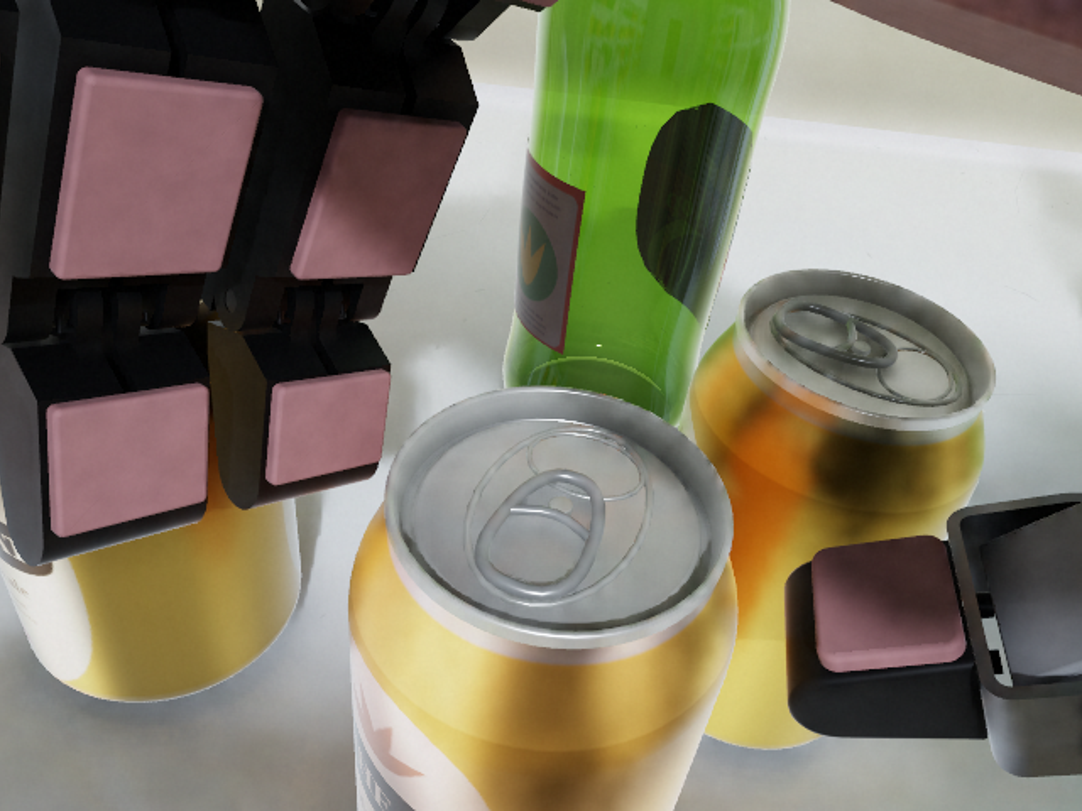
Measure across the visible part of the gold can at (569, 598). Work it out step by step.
Physical size ≈ 6.1 cm
Edges: (348, 598), (737, 598)
Size in pixels = 737 − 348 = 389 px
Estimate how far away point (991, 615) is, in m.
0.133
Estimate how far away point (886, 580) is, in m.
0.137
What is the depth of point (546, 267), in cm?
28.1
